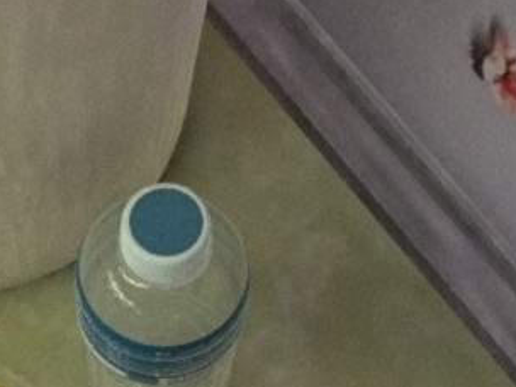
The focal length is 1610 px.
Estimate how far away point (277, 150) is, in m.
0.735
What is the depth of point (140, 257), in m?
0.535
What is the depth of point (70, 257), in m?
0.702
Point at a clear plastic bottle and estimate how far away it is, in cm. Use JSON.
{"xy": [151, 362], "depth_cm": 57.7}
